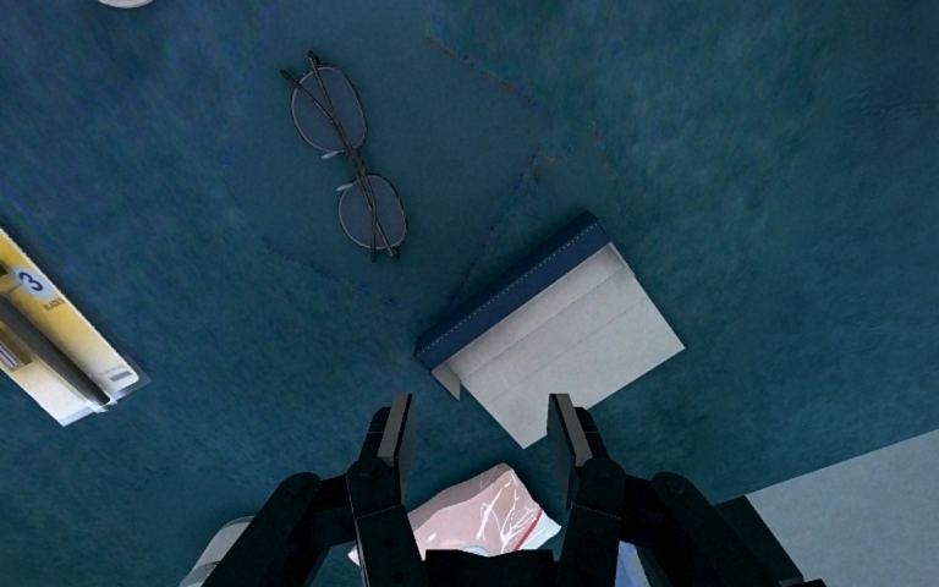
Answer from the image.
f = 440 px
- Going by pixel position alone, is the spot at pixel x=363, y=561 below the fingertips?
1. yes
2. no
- 1
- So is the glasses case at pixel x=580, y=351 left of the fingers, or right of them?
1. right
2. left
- 1
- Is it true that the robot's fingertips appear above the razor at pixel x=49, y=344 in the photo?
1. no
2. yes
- 1
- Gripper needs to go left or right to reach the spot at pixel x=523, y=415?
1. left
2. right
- 2
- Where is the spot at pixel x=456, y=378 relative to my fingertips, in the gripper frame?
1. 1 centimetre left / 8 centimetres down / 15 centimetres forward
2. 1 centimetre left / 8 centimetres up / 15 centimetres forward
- 1
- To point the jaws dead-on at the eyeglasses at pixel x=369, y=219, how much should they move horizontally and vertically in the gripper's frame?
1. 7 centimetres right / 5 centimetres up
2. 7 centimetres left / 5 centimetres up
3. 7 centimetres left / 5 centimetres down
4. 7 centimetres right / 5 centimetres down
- 2
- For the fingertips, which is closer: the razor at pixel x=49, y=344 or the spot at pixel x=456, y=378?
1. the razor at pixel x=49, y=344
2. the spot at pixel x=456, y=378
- 2
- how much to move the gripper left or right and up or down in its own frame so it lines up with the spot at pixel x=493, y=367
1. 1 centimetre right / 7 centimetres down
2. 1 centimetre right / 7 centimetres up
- 1
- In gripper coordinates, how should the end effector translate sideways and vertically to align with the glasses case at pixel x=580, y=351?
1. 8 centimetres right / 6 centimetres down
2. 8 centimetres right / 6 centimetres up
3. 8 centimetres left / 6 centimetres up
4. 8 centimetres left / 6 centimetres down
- 1
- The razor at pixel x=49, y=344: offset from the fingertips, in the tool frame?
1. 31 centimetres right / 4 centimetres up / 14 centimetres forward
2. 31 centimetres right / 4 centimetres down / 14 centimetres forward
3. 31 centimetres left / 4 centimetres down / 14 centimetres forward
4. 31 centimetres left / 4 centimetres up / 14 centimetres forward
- 3
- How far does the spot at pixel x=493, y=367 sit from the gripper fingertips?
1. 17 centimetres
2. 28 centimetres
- 1
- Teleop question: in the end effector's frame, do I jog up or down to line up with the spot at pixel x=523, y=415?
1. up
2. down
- 2
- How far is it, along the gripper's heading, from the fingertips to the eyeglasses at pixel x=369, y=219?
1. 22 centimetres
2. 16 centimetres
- 2
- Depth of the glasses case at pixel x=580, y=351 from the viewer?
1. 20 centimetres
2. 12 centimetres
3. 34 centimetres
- 3
